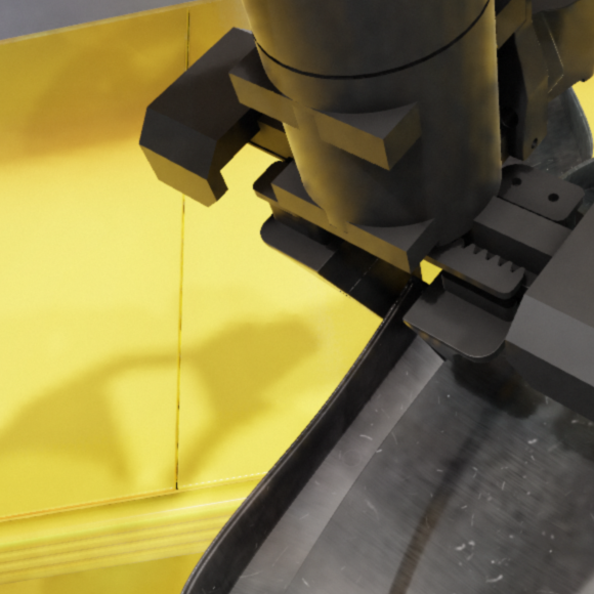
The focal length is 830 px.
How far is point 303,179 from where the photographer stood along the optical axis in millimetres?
227

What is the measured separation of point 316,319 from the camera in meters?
0.486

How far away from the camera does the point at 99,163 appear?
618 millimetres

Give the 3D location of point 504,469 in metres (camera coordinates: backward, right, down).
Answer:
(-0.296, 0.075, 0.062)

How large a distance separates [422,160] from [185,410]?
11.58 inches

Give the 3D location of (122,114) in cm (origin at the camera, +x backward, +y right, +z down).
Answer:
(-65.4, -13.7, -14.3)

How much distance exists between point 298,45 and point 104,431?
331 millimetres

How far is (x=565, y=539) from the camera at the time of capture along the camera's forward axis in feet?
0.912

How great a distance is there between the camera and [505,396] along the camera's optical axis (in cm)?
31.0

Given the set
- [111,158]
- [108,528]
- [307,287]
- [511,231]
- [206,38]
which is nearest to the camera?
[511,231]

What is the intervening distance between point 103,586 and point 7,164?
560 mm

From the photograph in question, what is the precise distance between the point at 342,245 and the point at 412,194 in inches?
2.35

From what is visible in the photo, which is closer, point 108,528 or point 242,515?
point 242,515

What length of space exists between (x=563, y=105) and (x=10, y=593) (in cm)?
84.3

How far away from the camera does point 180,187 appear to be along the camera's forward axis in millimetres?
285

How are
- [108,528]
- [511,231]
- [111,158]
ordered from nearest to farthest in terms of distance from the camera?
[511,231]
[108,528]
[111,158]

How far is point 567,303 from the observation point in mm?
198

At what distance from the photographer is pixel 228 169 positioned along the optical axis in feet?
1.927

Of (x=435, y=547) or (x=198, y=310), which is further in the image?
(x=198, y=310)

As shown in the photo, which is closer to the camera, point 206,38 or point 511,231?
point 511,231

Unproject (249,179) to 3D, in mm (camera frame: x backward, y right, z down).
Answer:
(-576, -33, -81)

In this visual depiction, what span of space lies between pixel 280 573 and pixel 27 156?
454 millimetres

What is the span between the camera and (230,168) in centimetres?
58.8
